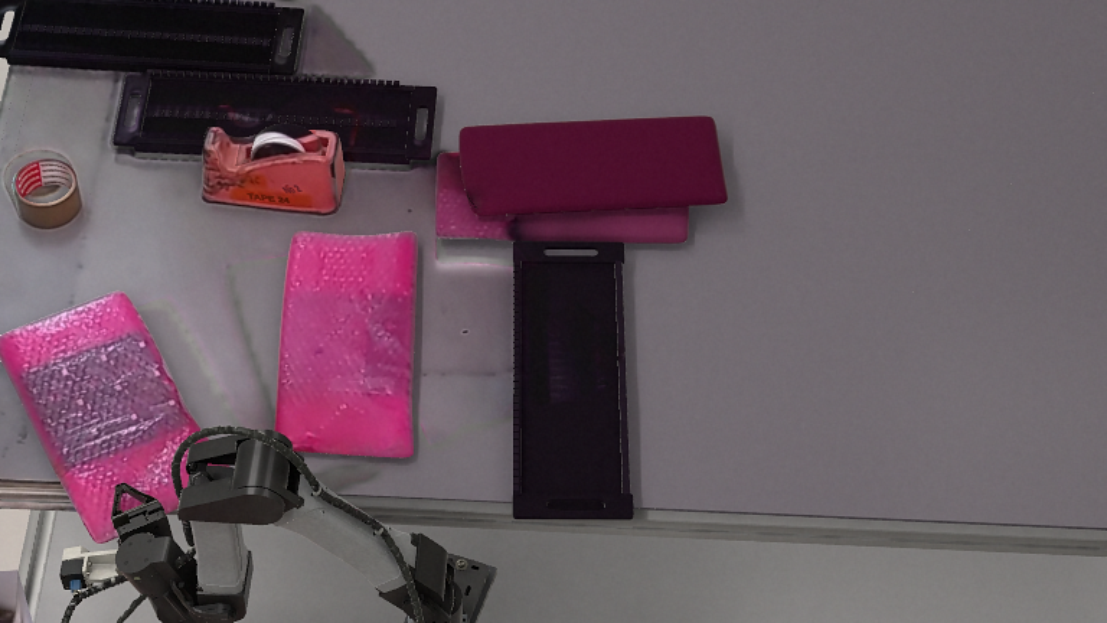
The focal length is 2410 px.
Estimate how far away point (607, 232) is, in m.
3.378
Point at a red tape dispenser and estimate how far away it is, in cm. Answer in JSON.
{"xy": [299, 182], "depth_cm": 338.5}
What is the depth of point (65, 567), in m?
2.994
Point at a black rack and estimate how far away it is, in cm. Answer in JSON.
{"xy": [561, 375], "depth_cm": 322.3}
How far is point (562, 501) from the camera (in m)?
3.096
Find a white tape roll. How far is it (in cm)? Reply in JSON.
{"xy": [281, 143], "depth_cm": 335.7}
